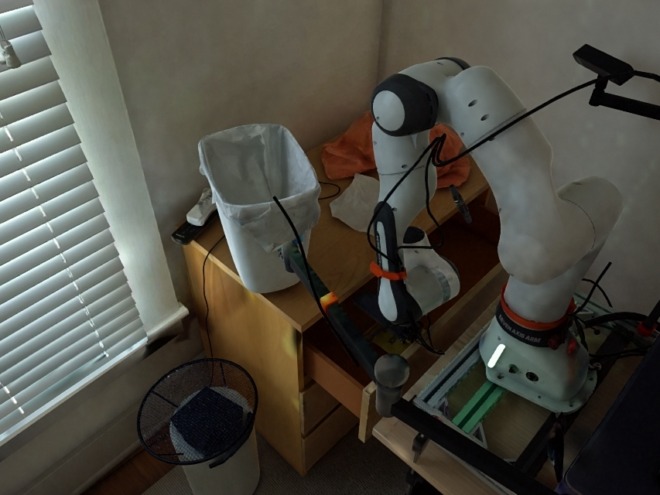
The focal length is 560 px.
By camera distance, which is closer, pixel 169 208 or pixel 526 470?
pixel 526 470

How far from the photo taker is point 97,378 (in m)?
1.479

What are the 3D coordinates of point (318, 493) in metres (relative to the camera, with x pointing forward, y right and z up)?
(1.686, -0.035, -0.743)

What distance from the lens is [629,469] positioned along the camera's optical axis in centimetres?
82.0

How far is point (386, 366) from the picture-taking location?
596mm

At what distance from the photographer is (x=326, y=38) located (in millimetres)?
1587

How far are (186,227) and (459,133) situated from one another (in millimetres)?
748

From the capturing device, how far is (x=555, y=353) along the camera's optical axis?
1022 mm

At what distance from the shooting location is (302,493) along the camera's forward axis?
5.529ft

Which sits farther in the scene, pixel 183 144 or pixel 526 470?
pixel 183 144

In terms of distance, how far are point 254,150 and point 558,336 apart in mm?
737

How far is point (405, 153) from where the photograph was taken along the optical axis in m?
1.032

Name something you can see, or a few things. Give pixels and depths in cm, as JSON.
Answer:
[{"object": "black remote control", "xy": [182, 237], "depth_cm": 136.1}]

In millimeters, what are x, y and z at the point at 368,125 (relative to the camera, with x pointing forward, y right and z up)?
(1566, 108, 342)

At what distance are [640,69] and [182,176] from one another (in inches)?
43.94

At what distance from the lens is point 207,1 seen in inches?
48.49

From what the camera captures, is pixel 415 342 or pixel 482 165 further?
pixel 415 342

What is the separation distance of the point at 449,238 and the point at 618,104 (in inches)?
25.32
